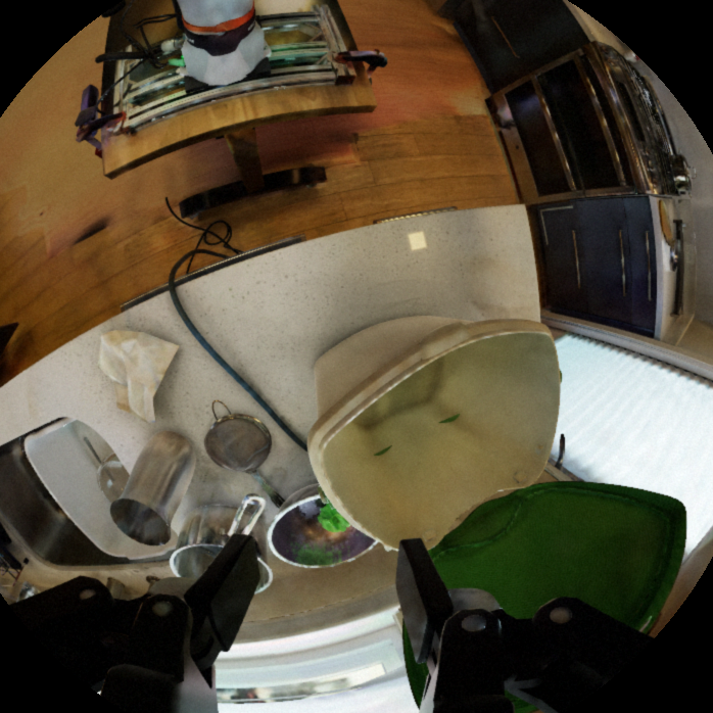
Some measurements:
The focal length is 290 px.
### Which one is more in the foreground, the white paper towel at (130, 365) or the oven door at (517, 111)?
The white paper towel.

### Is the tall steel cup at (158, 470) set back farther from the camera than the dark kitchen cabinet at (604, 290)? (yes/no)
No.

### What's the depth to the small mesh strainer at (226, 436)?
35.5cm.

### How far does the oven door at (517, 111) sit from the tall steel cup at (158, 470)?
203.1cm.

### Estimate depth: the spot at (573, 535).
18.3cm.

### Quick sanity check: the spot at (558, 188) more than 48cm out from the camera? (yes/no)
Yes.

